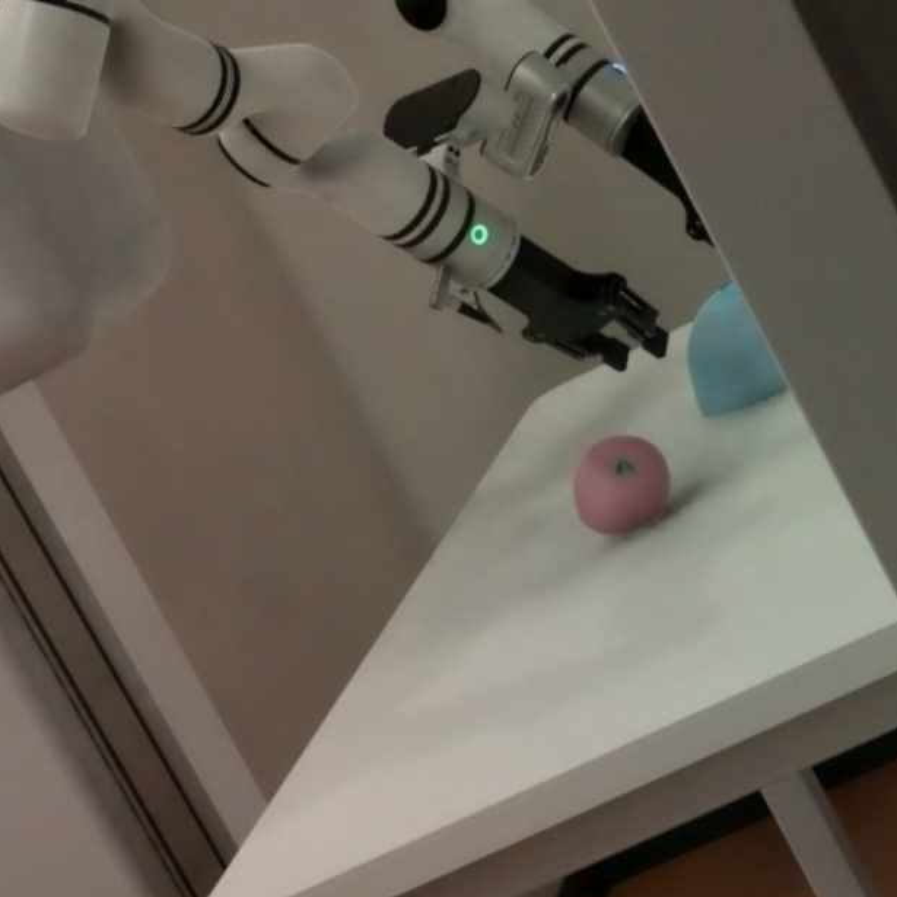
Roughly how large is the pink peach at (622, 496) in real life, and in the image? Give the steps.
True size: about 6.7 cm
Endpoints: (622, 434), (622, 535)
Size in pixels = 535 - 434 = 101 px
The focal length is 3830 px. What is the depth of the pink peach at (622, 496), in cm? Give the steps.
Distance = focal length * true size / size in pixels = 3830 * 6.7 / 101 = 254.1 cm
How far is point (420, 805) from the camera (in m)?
2.133
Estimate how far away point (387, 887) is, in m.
2.081
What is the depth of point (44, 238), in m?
2.534
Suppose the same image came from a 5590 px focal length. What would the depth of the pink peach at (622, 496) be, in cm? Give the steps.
Distance = focal length * true size / size in pixels = 5590 * 6.7 / 101 = 370.8 cm
